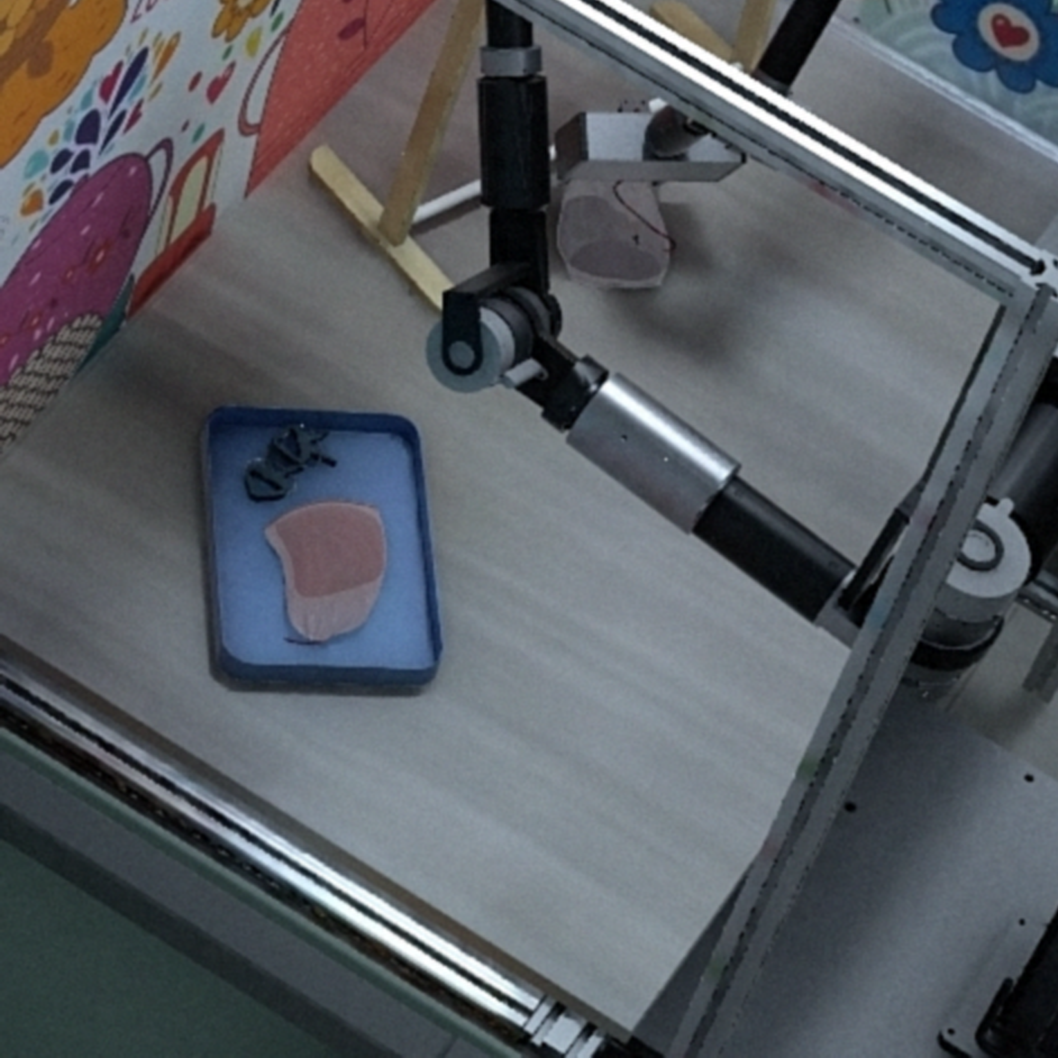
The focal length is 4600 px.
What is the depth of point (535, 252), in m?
3.446
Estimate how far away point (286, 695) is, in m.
3.795
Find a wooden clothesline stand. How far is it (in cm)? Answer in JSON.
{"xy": [326, 169], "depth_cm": 414.3}
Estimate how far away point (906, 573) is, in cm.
307.3
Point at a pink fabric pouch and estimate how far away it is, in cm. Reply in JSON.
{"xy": [333, 594], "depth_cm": 384.8}
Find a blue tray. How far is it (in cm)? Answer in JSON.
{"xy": [396, 616], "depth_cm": 387.1}
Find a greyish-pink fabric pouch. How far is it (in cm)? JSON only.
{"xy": [623, 245], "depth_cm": 418.1}
